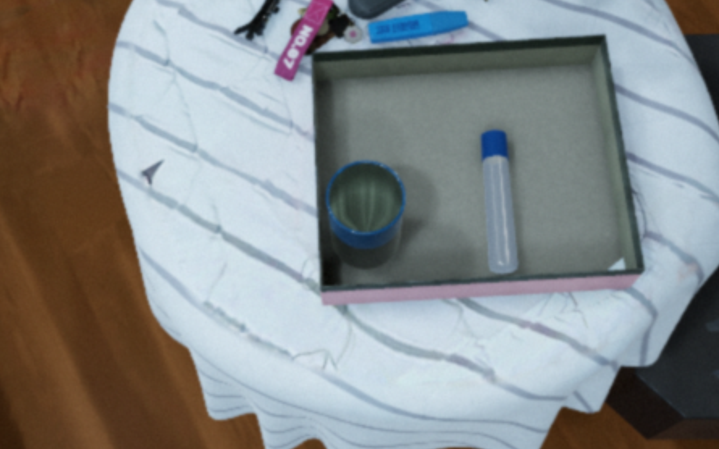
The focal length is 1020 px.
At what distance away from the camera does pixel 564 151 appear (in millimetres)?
1007

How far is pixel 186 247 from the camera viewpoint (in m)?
0.976

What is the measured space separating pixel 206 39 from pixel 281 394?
1.229 ft

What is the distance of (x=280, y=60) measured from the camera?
1.026 meters

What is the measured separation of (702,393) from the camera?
56.75 inches

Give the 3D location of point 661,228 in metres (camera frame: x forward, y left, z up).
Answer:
(0.980, -0.287, -0.004)

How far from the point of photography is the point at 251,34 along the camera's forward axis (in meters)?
1.041

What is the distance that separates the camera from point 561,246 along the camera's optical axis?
975 mm

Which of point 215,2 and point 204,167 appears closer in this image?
point 204,167

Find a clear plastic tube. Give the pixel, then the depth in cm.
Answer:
[491, 172], 97.5 cm

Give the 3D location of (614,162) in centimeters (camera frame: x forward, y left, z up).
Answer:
(97.7, -24.3, 5.9)

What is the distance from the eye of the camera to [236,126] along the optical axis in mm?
1019

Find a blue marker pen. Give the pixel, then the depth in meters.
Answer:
[424,29], 1.041 meters

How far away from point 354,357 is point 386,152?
20.7 centimetres

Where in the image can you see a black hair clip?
(257, 21)

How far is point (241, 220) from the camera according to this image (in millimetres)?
983

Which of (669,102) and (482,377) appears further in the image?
(669,102)

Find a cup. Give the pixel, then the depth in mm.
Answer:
[361, 201], 964 mm

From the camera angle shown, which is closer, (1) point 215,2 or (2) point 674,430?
(1) point 215,2

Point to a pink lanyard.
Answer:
(312, 34)

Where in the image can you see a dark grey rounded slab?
(382,0)

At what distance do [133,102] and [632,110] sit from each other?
1.657 ft

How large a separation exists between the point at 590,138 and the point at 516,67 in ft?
0.342
